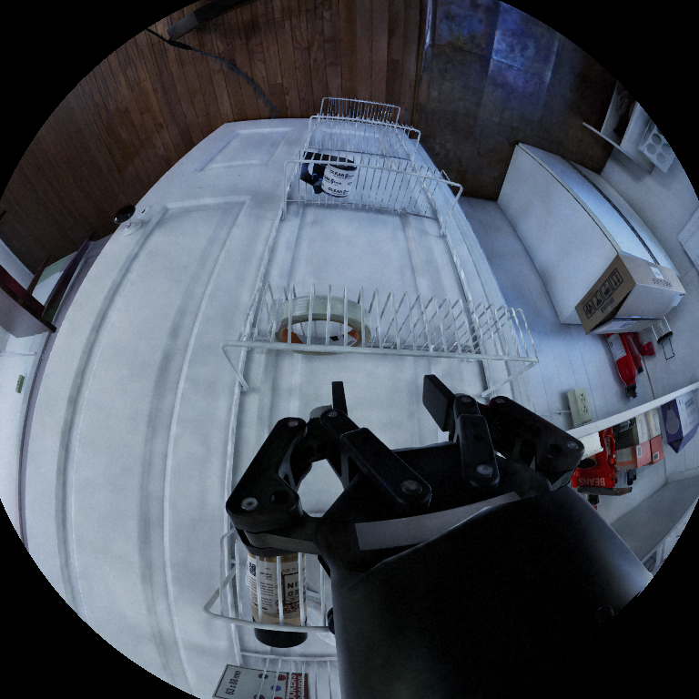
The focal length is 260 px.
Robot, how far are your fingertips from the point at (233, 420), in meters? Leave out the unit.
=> 0.158
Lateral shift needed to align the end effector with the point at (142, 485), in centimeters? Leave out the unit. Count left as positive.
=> +26.4
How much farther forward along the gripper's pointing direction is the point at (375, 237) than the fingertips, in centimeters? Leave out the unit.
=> 30.6
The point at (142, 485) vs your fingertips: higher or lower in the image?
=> lower
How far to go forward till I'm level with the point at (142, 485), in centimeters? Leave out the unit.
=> 2.1
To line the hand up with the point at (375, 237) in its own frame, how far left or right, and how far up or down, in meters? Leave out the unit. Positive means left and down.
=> -0.051, -0.135
